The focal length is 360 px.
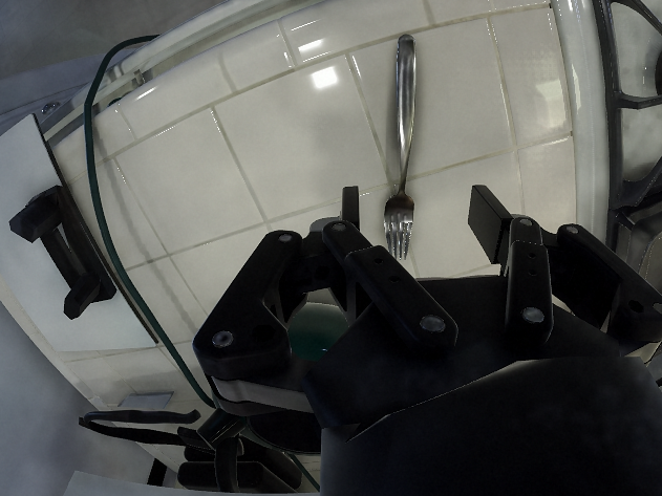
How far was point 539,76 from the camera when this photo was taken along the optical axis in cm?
23.0

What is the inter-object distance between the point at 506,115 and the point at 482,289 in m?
0.216

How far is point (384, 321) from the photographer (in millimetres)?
89

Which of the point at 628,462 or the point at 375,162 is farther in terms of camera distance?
the point at 375,162

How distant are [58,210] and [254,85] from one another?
22.7cm

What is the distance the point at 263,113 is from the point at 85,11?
131.5 centimetres

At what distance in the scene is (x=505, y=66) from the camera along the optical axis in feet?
0.754

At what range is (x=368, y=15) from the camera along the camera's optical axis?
217 mm

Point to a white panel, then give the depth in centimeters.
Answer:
(61,286), 35.4 centimeters

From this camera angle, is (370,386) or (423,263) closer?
(370,386)

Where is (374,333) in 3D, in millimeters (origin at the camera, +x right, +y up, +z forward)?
(10, -21, 86)

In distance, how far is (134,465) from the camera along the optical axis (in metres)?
0.554

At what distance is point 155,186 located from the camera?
0.294 metres

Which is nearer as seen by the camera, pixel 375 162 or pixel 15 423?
pixel 375 162

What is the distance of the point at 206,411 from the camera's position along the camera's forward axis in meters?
0.479

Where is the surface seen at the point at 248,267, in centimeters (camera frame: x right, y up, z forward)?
(-2.5, -0.6, 10.7)

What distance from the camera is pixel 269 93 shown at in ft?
0.824

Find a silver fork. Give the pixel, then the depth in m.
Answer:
[397,210], 0.296 m

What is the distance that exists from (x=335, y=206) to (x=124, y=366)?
0.386 meters
